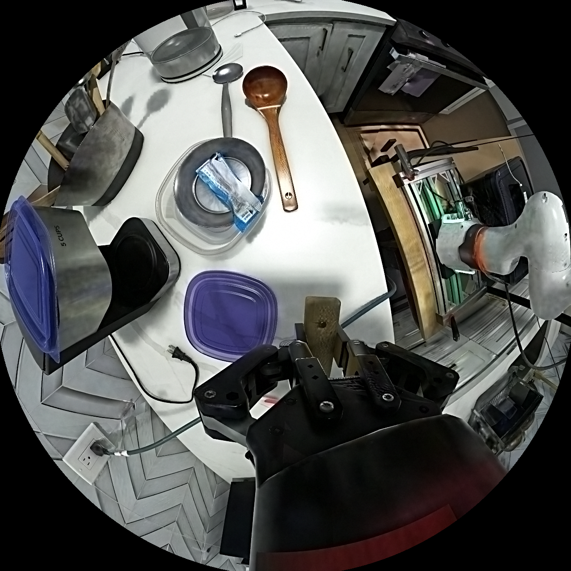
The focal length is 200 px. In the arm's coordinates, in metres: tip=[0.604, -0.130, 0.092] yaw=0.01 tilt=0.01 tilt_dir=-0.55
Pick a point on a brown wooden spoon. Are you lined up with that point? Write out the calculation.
Brown wooden spoon: at (269, 99)
Spot straight below the gripper: (298, 288)
Error right in the picture ~ -0.062 m
Error up in the picture ~ 0.351 m
Picture right, in the arm's axes = (cos(yaw), sin(yaw)) = (cos(0.01), sin(0.01)) = (1.000, 0.010)
Picture up, in the arm's axes = (-sin(yaw), cos(yaw)) = (-0.010, 1.000)
Move = error right * picture right + error up * picture up = -0.062 * (1.000, 0.010) + 0.351 * (-0.010, 1.000) = (-0.066, 0.350) m
Goal = tip + move = (0.604, -0.130) + (-0.066, 0.350) = (0.538, 0.220) m
Length of the move = sqrt((-0.066)**2 + 0.350**2) = 0.356 m
Lined up (within 0.02 m)? 0.356 >= 0.02, so no
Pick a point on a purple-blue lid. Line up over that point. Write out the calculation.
Purple-blue lid: at (233, 331)
Spot straight below the gripper: (298, 288)
Error right in the picture ~ -0.114 m
Error up in the picture ~ -0.081 m
Picture right, in the arm's axes = (cos(yaw), sin(yaw)) = (cos(0.01), sin(0.01)) = (1.000, 0.010)
Picture up, in the arm's axes = (-sin(yaw), cos(yaw)) = (-0.010, 1.000)
Move = error right * picture right + error up * picture up = -0.114 * (1.000, 0.010) + (-0.081) * (-0.010, 1.000) = (-0.113, -0.082) m
Goal = tip + move = (0.604, -0.130) + (-0.113, -0.082) = (0.491, -0.212) m
Length of the move = sqrt((-0.113)**2 + (-0.082)**2) = 0.140 m
Lined up before the move (within 0.02 m)? 0.140 >= 0.02, so no
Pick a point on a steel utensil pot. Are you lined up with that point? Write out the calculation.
Steel utensil pot: at (109, 166)
Spot straight below the gripper: (298, 288)
Error right in the picture ~ -0.341 m
Error up in the picture ~ 0.225 m
Picture right, in the arm's axes = (cos(yaw), sin(yaw)) = (cos(0.01), sin(0.01)) = (1.000, 0.010)
Picture up, in the arm's axes = (-sin(yaw), cos(yaw)) = (-0.010, 1.000)
Move = error right * picture right + error up * picture up = -0.341 * (1.000, 0.010) + 0.225 * (-0.010, 1.000) = (-0.343, 0.222) m
Goal = tip + move = (0.604, -0.130) + (-0.343, 0.222) = (0.261, 0.092) m
Length of the move = sqrt((-0.343)**2 + 0.222**2) = 0.409 m
Lined up (within 0.02 m)? 0.409 >= 0.02, so no
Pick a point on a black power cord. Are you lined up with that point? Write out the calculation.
Black power cord: at (176, 353)
Spot straight below the gripper: (298, 288)
Error right in the picture ~ -0.234 m
Error up in the picture ~ -0.137 m
Picture right, in the arm's axes = (cos(yaw), sin(yaw)) = (cos(0.01), sin(0.01)) = (1.000, 0.010)
Picture up, in the arm's axes = (-sin(yaw), cos(yaw)) = (-0.010, 1.000)
Move = error right * picture right + error up * picture up = -0.234 * (1.000, 0.010) + (-0.137) * (-0.010, 1.000) = (-0.233, -0.139) m
Goal = tip + move = (0.604, -0.130) + (-0.233, -0.139) = (0.371, -0.269) m
Length of the move = sqrt((-0.233)**2 + (-0.139)**2) = 0.271 m
Lined up (within 0.02 m)? 0.271 >= 0.02, so no
